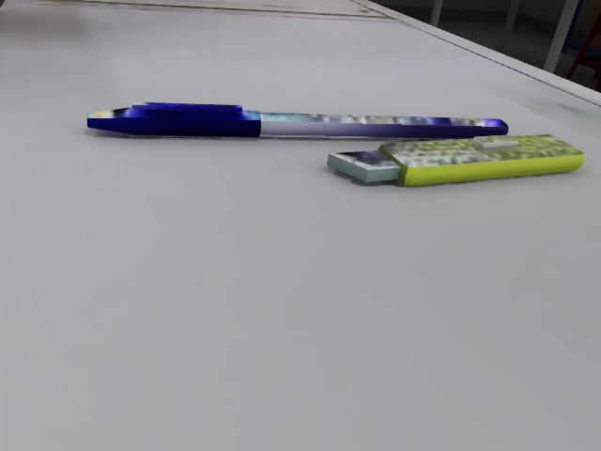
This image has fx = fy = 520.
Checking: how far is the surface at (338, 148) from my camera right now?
It's roughly 7.2 inches from the lens.
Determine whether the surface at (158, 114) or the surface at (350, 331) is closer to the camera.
Should be the surface at (350, 331).
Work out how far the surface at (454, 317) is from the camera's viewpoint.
The surface at (454, 317) sits about 4.4 inches away.
